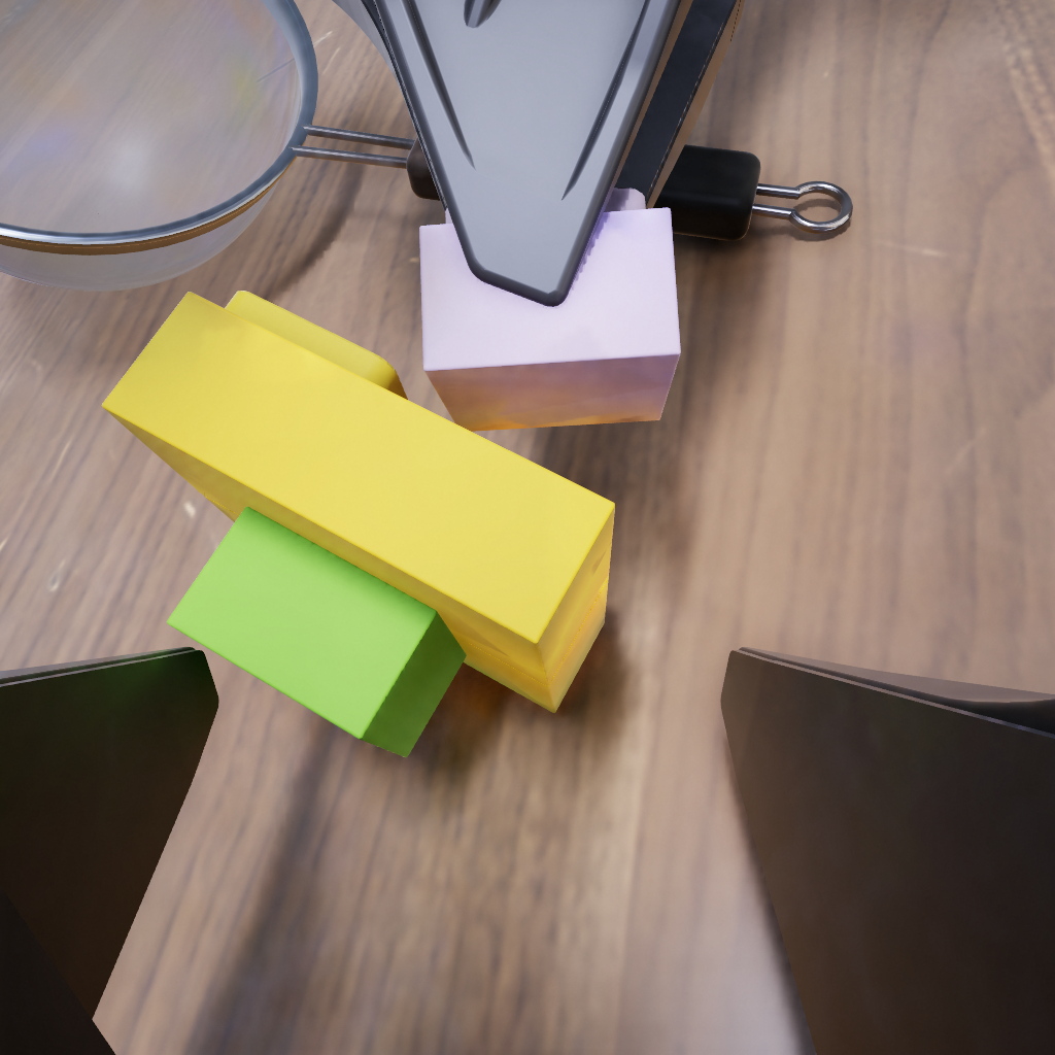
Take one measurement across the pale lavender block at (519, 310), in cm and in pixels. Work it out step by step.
True span ≈ 3.2 cm
Edges: (422, 316), (676, 301)
Apparent span = √((676 - 422)² + (316 - 301)²) = 254 px
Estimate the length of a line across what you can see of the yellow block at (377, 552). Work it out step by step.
True span ≈ 7.5 cm
Edges: (110, 392), (576, 672)
Apparent span = √((576 - 110)² + (672 - 392)²) = 544 px
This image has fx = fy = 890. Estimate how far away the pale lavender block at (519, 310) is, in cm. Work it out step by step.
Distance from the camera = focal length · true span / apparent span = 890 · 3.2 / 254 = 11.2 cm
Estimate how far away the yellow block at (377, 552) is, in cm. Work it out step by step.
Distance from the camera = focal length · true span / apparent span = 890 · 7.5 / 544 = 12.3 cm
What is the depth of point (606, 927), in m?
0.138
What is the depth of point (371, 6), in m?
0.156
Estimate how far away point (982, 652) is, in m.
0.148
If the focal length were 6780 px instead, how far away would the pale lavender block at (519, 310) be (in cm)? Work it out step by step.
Distance from the camera = focal length · true span / apparent span = 6780 · 3.2 / 254 = 85.4 cm
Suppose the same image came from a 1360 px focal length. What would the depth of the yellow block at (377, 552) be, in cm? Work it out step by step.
Distance from the camera = focal length · true span / apparent span = 1360 · 7.5 / 544 = 18.8 cm
